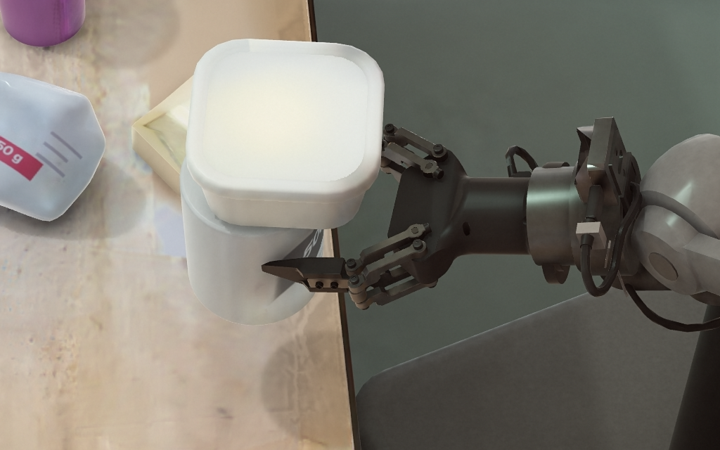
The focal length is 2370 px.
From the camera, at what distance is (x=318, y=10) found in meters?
3.07

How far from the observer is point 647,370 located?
2.45m

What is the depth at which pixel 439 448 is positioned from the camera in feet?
7.85

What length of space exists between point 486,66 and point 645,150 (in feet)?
0.77

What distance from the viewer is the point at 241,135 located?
147.0 cm

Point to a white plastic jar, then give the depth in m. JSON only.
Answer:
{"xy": [288, 179], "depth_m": 1.451}

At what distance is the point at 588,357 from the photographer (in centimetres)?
246.2

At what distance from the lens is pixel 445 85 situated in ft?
9.86

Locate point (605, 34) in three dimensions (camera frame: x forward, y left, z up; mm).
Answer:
(3064, -317, 246)

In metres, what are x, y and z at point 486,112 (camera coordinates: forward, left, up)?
(2.981, -0.159, 0.142)

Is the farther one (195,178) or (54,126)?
(54,126)

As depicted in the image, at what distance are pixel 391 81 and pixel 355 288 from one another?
153.9cm

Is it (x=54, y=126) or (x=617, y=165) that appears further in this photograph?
(x=54, y=126)

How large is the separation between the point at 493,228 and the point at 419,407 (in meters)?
0.95

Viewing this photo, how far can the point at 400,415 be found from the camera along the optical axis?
2413 millimetres

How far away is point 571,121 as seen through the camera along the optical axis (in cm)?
297.6

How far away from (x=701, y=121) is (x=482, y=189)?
1.54 m

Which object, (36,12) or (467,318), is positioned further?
(467,318)
